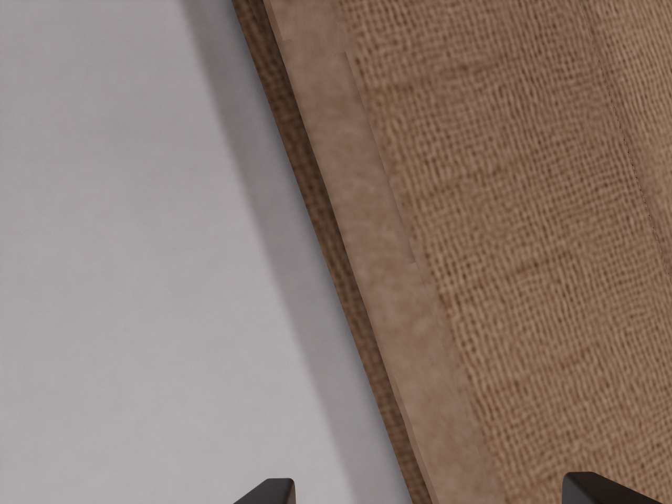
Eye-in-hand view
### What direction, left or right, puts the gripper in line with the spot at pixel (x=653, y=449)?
right

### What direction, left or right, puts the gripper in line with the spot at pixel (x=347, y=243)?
left

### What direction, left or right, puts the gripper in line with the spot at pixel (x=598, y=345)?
right

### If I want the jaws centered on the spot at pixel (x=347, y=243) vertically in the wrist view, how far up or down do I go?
up: 28mm

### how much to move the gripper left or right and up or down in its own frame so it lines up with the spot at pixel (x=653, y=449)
right: 78mm and down: 37mm

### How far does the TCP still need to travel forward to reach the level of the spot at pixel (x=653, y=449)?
101mm

